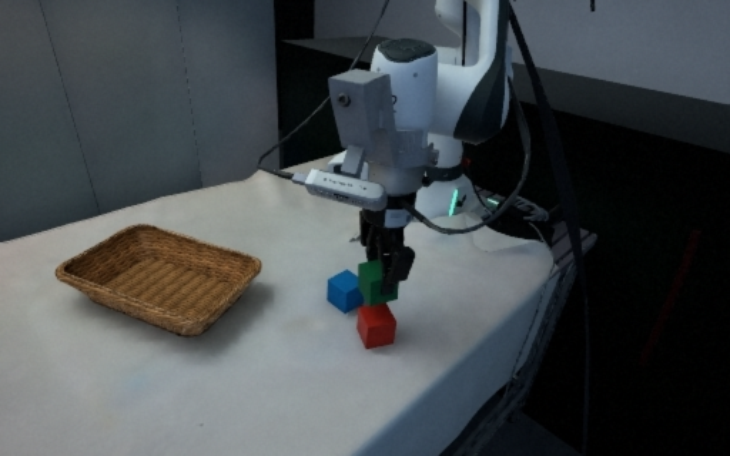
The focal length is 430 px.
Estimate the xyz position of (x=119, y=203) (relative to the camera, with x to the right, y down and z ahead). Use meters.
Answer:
(-0.912, -0.093, 1.587)

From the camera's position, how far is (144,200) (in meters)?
1.651

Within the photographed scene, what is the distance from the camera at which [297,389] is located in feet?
2.030

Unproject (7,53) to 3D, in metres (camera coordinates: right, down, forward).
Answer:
(-1.003, -0.491, 1.202)

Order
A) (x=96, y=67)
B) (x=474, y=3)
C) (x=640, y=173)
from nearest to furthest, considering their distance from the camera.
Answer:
(x=474, y=3) < (x=640, y=173) < (x=96, y=67)

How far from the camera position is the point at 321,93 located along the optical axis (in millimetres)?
1696

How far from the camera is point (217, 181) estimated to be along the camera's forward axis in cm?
184.5

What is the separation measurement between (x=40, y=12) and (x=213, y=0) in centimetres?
53.2

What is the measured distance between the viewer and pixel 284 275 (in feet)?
2.773

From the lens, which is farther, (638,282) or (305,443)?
(638,282)

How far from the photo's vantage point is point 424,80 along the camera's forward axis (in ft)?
1.608

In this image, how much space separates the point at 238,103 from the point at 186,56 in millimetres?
276

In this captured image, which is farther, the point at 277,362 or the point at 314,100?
the point at 314,100

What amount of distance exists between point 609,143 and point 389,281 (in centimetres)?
73.8

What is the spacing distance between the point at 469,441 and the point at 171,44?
62.79 inches

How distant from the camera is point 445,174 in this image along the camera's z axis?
3.255 feet

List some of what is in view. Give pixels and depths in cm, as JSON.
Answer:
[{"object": "brown wicker basket", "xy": [157, 274], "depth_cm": 80.8}, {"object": "red block", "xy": [381, 325], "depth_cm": 67.5}, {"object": "green block", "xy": [372, 270], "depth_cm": 66.3}, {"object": "blue block", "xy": [347, 284], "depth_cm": 75.6}]

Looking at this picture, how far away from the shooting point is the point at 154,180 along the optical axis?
1647 millimetres
